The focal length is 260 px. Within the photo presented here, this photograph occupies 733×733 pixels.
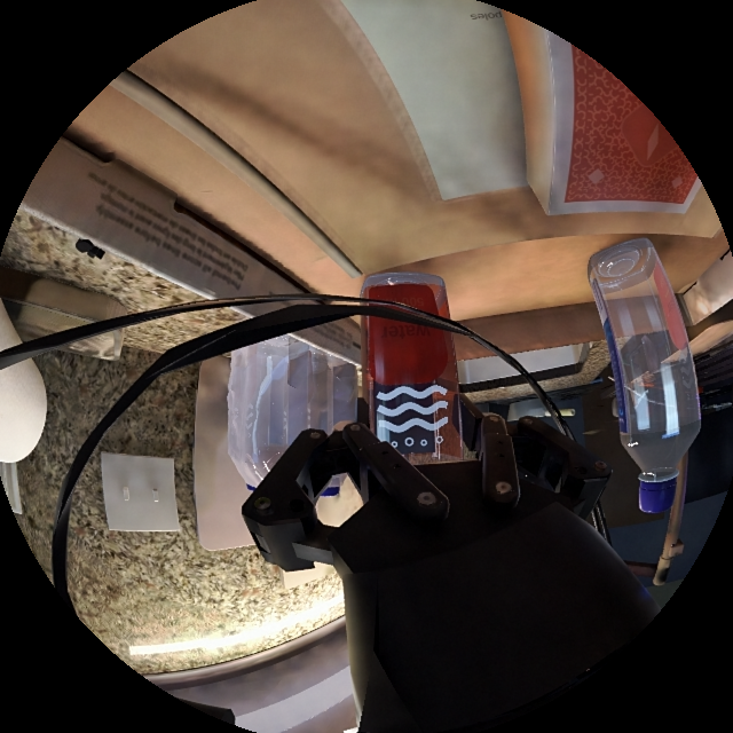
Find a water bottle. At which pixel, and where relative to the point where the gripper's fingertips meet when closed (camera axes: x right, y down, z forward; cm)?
(657, 379), offset (13.7, -1.9, -8.7)

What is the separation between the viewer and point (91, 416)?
212mm

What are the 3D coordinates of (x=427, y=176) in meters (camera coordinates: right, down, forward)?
(0.020, -0.060, 0.067)

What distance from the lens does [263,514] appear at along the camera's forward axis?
0.066 meters

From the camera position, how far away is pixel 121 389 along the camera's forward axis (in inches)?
10.12

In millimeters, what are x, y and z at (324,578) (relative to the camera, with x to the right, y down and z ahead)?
(-90, 455, 431)

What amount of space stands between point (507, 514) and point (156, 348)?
418mm

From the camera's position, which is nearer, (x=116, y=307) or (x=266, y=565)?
(x=116, y=307)

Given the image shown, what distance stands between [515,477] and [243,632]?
1.848 feet

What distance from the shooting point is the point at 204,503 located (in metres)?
0.290

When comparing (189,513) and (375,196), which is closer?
(375,196)

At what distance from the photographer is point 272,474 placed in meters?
0.085

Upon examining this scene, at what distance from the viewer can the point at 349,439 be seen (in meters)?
0.111

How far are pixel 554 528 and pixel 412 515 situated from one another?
0.040 m

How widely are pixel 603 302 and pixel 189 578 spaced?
1.926ft

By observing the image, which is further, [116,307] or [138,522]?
[138,522]

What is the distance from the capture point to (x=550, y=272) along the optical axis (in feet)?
0.499

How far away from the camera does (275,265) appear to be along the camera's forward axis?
0.152m
